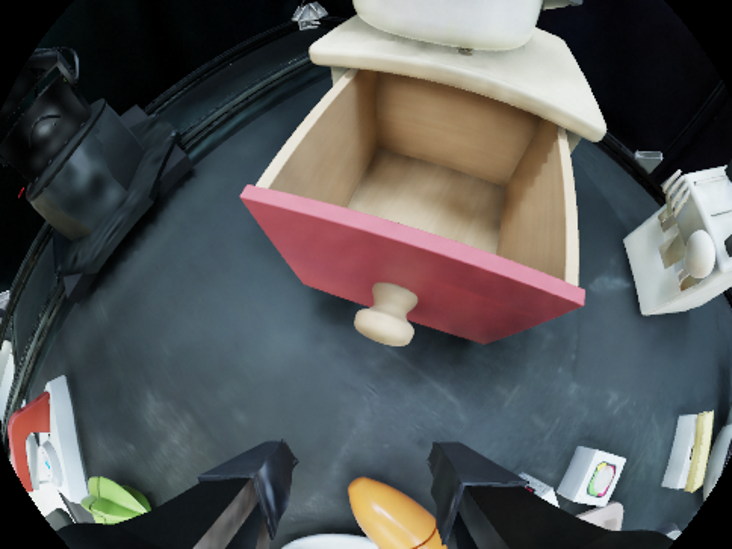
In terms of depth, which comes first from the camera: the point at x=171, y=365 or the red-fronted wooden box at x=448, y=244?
The red-fronted wooden box at x=448, y=244
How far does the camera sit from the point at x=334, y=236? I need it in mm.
86 mm
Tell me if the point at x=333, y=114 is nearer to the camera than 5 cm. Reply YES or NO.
NO
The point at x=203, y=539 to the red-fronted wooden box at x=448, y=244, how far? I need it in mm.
88 mm
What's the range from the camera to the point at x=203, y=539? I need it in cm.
2.7 cm
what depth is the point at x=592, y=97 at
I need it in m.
0.090 m
